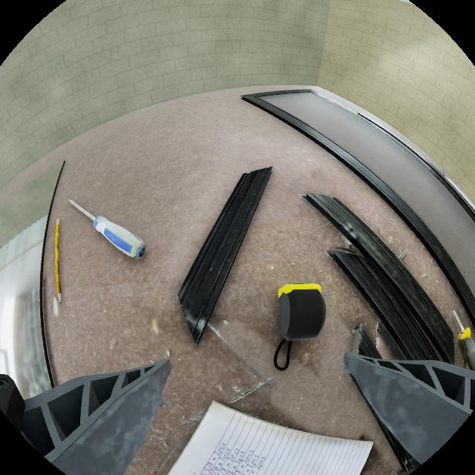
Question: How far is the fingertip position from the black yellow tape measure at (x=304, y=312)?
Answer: roughly 107 millimeters

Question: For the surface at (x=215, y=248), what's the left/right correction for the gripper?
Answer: 37 millimeters to the left

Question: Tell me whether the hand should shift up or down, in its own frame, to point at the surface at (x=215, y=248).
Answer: up

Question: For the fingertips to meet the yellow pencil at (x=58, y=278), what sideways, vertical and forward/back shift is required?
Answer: 292 millimeters to the left / 7 millimeters up / 153 millimeters forward

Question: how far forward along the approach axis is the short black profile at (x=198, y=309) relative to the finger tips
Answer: roughly 140 millimeters

